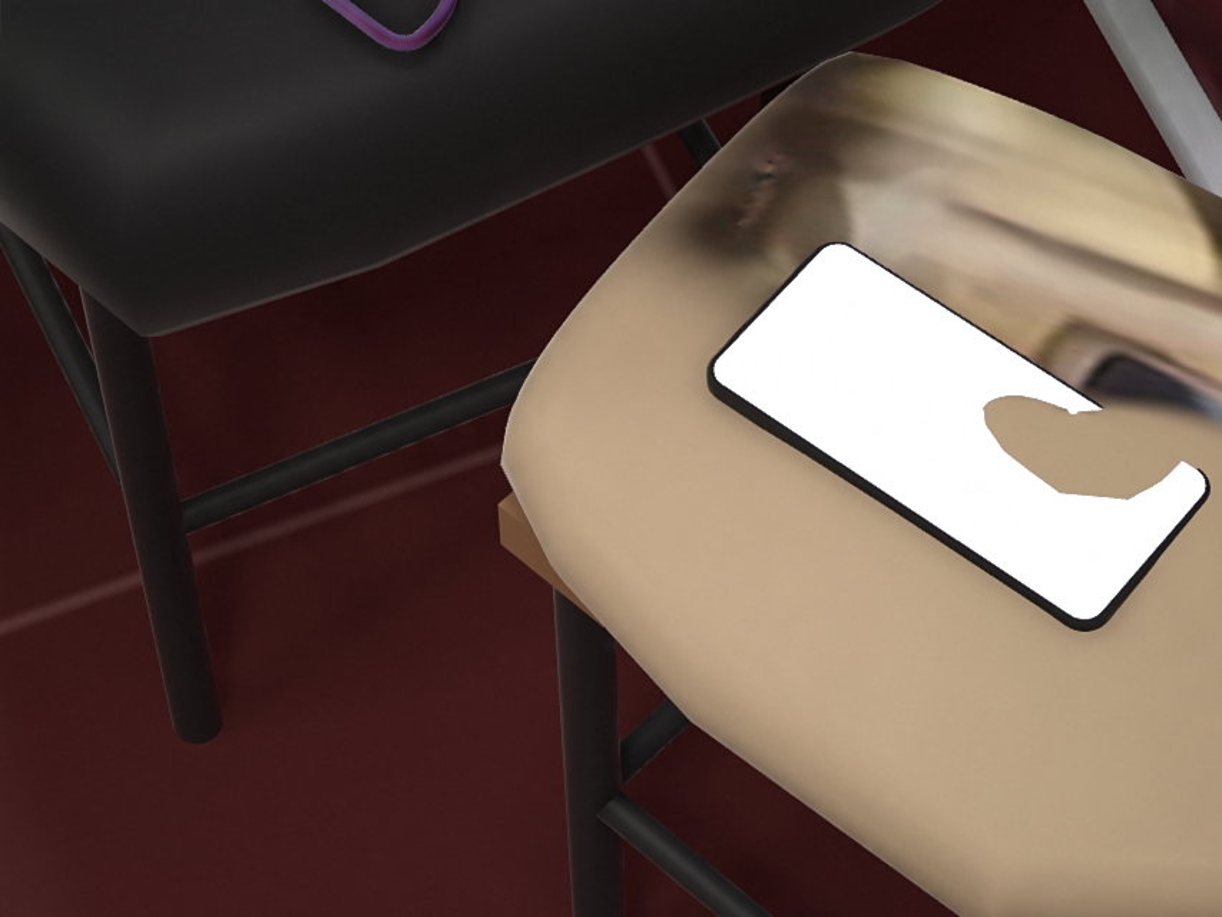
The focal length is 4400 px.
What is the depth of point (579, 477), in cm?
147.0
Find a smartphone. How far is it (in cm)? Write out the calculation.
Position in the image: (812, 364)
Endpoints: (760, 305), (1156, 562)
Span in the image = sqrt((1156 - 760)^2 + (562 - 305)^2) = 472 px
Physical span: about 16.2 cm
Depth = focal length * physical span / span in the image = 4400 * 16.2 / 472 = 151.0 cm
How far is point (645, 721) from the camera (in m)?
1.717
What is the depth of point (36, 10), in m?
1.542
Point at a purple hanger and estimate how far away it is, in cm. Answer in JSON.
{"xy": [355, 17], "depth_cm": 152.0}
